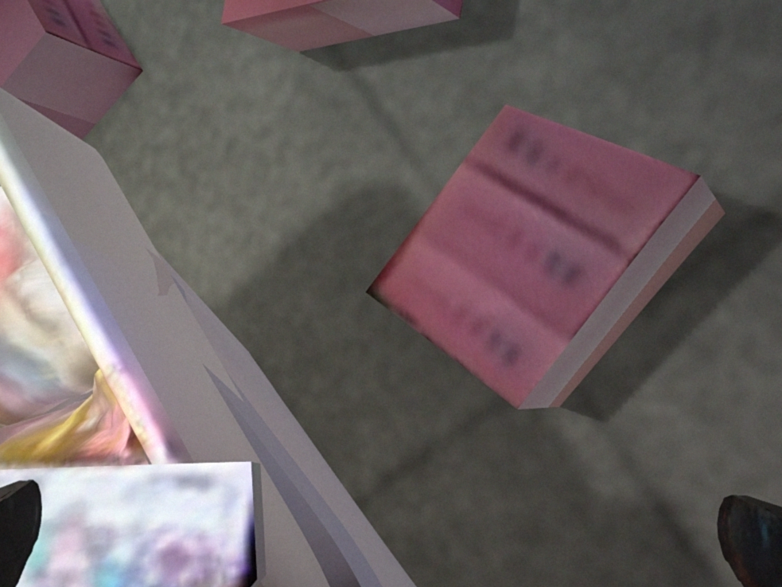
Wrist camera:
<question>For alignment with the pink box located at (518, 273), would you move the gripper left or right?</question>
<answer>right</answer>
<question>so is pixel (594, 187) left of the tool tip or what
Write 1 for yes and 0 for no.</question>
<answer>0</answer>
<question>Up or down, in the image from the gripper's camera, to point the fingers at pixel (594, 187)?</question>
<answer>up</answer>
